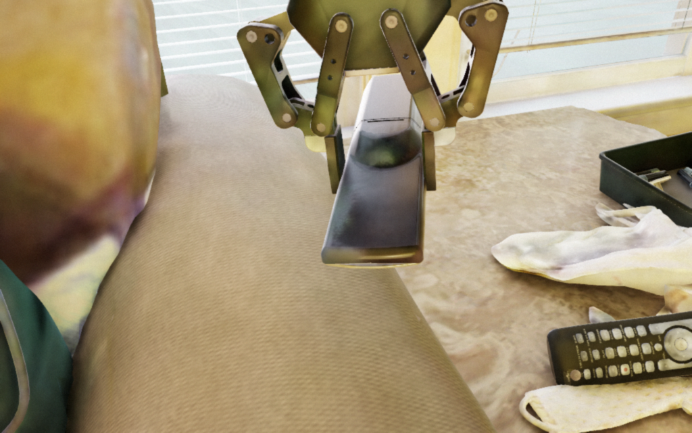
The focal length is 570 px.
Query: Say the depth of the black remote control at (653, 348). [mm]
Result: The black remote control at (653, 348) sits about 460 mm away.
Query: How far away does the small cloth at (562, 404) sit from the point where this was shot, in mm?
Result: The depth is 446 mm.
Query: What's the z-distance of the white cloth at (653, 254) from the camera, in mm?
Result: The depth is 502 mm.
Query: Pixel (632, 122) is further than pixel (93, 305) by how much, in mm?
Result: 698 mm farther.
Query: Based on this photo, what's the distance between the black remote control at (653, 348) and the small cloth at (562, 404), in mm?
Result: I get 89 mm.
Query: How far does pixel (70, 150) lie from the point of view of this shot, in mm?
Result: The camera is 412 mm from pixel (70, 150).
